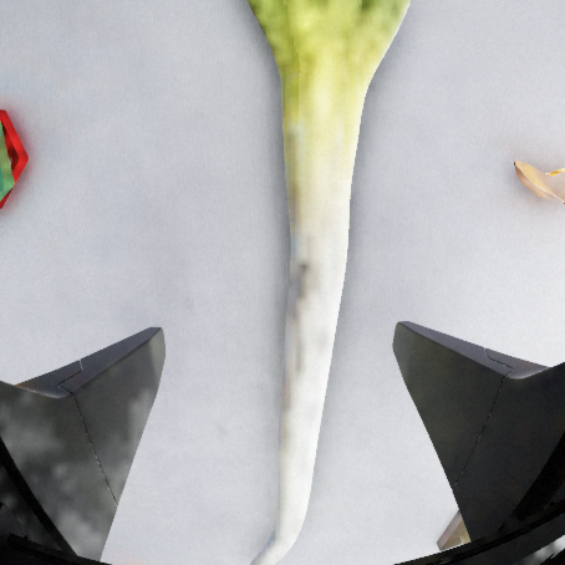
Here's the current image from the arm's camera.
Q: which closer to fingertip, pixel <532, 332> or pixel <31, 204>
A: Pixel <31, 204>.
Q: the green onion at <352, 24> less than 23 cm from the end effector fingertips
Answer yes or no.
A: Yes.
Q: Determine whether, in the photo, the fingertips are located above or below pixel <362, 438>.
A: Above.
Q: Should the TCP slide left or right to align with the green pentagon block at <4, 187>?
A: Left.
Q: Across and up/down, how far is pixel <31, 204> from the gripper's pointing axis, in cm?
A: 11.8 cm left / 4.3 cm up.
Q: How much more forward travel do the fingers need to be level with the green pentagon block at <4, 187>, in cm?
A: About 3.0 cm.
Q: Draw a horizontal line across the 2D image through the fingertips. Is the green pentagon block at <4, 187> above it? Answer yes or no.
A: Yes.
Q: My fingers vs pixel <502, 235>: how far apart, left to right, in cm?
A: 12.1 cm right.
